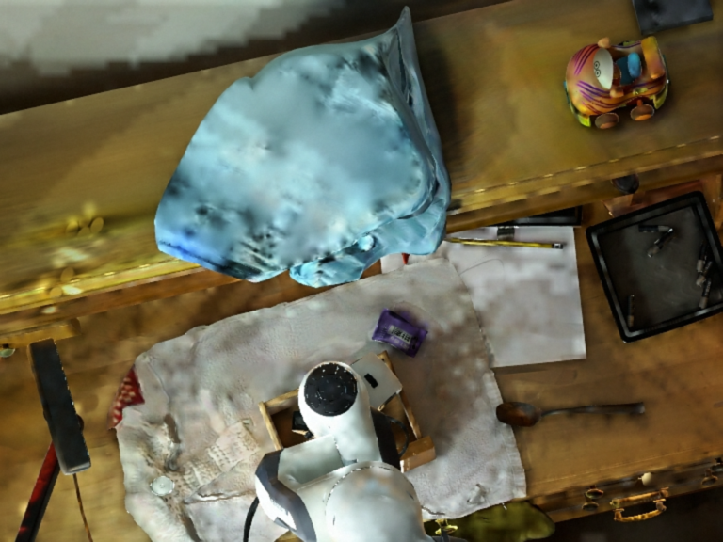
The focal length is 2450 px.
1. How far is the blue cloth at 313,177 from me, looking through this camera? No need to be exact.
About 10 ft
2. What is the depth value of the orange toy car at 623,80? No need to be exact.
About 10 ft
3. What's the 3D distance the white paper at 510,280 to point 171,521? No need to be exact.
About 2 ft
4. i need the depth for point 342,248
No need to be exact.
About 10 ft
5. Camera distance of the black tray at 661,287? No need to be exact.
About 11 ft
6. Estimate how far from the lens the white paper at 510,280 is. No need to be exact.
About 11 ft
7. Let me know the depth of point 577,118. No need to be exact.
About 10 ft
